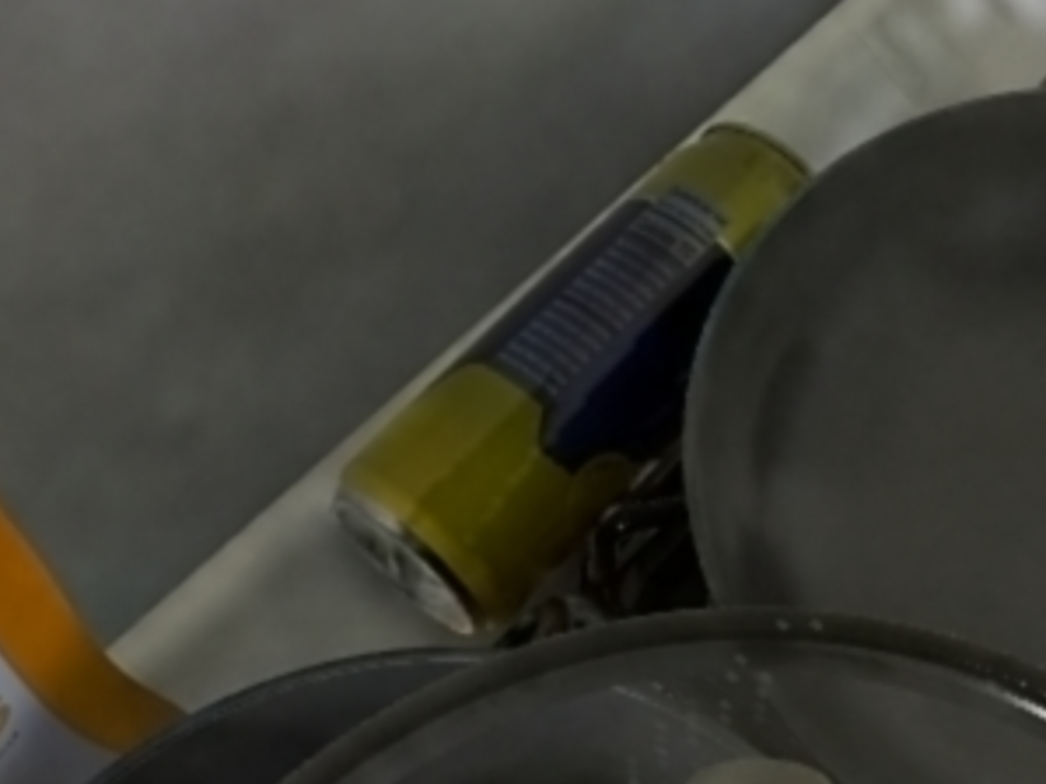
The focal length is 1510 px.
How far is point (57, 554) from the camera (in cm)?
40.2
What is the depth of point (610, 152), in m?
0.507
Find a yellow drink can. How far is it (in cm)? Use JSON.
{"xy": [495, 418], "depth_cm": 36.7}
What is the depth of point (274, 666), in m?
0.391
